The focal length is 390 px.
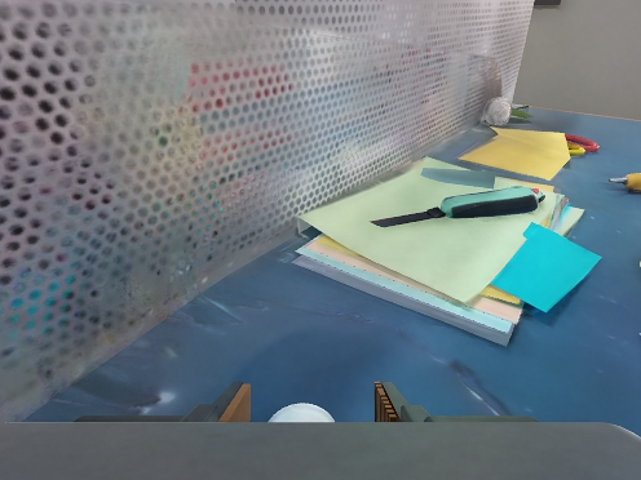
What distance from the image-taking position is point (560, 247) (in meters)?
0.426

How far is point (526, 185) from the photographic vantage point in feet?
1.830

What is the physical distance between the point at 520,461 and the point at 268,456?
40 mm

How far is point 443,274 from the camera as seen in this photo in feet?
1.235

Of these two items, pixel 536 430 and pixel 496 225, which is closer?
pixel 536 430

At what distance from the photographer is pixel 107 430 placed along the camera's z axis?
0.074 meters

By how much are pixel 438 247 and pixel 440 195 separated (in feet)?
0.443

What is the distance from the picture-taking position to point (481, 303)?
13.65 inches

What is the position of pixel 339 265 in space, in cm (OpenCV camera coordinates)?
(2.0, 2.6, 40.1)

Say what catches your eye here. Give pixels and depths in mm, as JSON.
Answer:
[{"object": "light blue paper strip", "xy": [473, 176], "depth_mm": 568}, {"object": "green paper sheet", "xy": [467, 249], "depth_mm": 414}, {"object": "yellow paper sheet", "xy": [549, 158], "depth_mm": 657}, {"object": "scissors", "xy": [577, 149], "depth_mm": 705}, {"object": "white ball", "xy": [504, 112], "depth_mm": 854}]

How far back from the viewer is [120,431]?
0.073 metres

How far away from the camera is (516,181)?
575 millimetres

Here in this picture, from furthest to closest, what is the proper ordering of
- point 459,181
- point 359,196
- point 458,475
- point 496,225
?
point 459,181 → point 359,196 → point 496,225 → point 458,475

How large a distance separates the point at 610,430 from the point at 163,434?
0.083 metres

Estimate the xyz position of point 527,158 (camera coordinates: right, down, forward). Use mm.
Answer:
(353, -140, 664)

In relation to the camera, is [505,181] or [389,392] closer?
[389,392]

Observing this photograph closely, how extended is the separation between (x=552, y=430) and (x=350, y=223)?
0.386 m

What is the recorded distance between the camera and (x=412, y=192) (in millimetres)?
533
